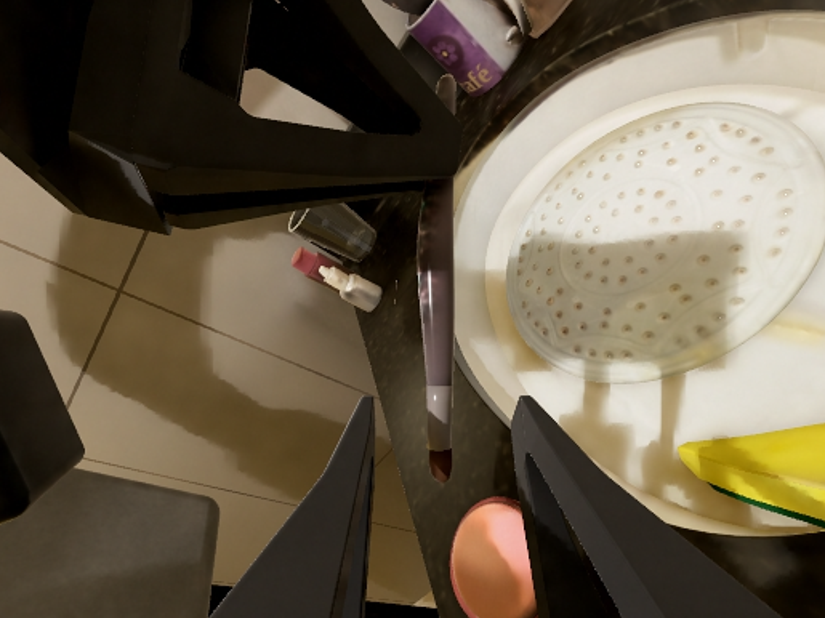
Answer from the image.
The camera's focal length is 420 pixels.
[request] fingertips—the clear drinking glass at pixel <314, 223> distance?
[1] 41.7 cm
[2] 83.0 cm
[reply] 1
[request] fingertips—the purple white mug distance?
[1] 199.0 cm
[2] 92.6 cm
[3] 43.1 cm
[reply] 3
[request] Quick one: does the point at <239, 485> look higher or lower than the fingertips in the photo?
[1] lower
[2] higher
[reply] 1
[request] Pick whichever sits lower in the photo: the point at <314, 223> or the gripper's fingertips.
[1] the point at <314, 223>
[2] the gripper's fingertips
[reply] 2
